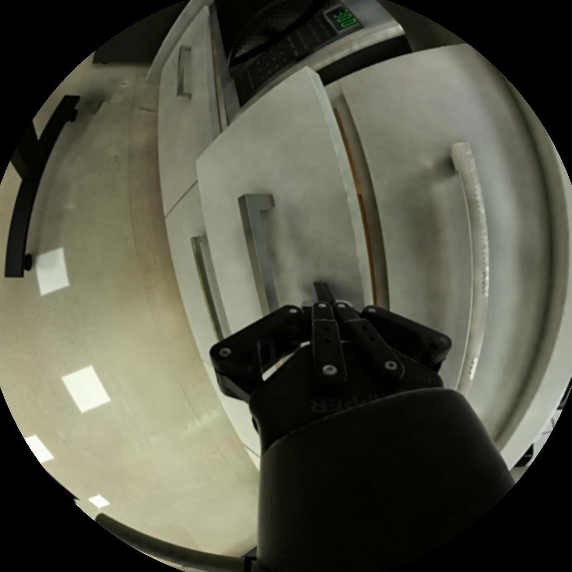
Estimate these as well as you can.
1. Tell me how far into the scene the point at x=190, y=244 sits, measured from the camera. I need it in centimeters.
42.8
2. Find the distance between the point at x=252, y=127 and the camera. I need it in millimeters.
169
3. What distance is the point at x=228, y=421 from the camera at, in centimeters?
76.9
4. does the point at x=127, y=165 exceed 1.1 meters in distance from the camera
No.
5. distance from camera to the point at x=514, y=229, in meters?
0.082
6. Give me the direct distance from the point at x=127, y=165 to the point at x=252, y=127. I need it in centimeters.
64.2
